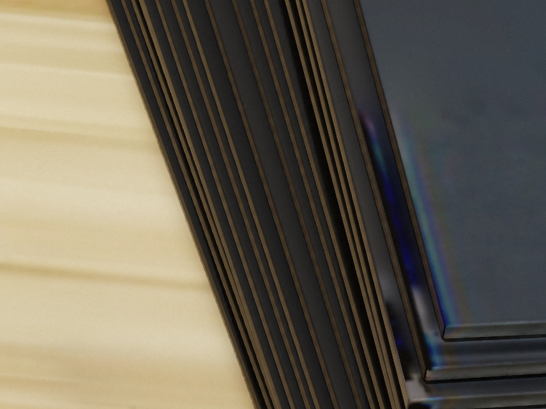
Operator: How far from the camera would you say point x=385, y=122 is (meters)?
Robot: 0.732
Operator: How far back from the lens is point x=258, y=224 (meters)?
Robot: 0.794
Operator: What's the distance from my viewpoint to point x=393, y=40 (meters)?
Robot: 0.750
